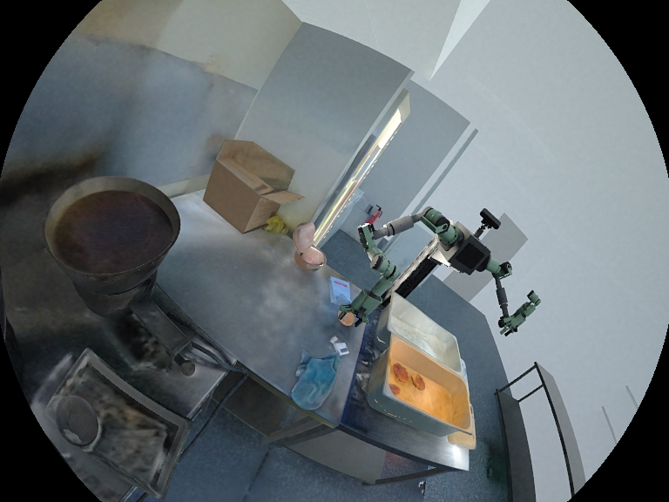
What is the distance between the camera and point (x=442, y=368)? ~94.0 centimetres
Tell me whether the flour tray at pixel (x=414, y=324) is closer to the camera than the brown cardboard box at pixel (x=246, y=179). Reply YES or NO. NO
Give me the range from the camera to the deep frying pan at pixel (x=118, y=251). ~41.4 centimetres
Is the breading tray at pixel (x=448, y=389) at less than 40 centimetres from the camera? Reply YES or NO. NO
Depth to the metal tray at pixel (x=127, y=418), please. ~30.9 centimetres
